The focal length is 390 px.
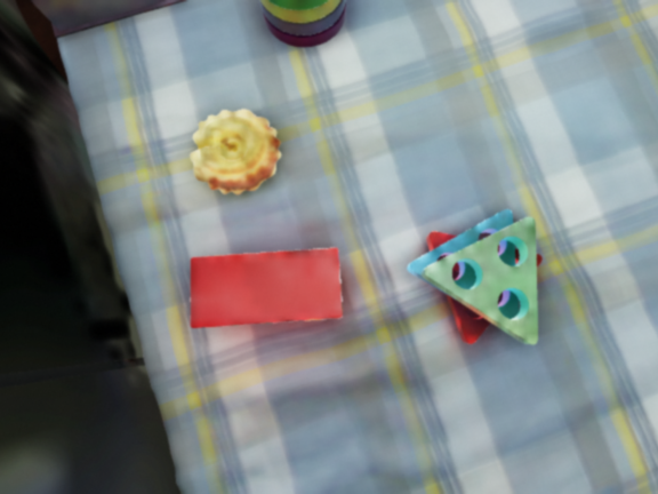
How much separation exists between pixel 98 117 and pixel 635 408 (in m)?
0.290

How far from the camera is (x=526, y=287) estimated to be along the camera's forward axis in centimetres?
15.7

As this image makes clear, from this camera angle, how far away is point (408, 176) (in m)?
0.193

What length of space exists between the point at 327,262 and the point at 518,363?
0.099 m

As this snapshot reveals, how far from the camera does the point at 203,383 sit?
178 mm

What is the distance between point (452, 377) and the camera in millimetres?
175

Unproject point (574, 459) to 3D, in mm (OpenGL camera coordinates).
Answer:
(107, -92, -166)

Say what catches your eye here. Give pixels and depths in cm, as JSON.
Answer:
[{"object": "green triangle block", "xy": [436, 275], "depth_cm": 15.9}, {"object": "grey-purple round block", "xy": [303, 26], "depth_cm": 19.5}, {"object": "round baked good", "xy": [240, 165], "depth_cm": 18.7}, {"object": "red rectangular block", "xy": [313, 277], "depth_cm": 15.8}]

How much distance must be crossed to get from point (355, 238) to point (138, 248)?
103 millimetres

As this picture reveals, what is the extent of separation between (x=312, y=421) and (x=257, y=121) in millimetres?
142

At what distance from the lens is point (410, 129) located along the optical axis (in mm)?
198

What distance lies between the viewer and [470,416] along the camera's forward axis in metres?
0.171

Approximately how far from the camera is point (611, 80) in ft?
0.651

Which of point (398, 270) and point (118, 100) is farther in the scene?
point (118, 100)

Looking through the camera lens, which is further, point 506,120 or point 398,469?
point 506,120

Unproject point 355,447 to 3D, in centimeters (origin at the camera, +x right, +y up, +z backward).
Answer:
(1.2, -8.7, -17.1)

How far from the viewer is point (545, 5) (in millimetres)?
206
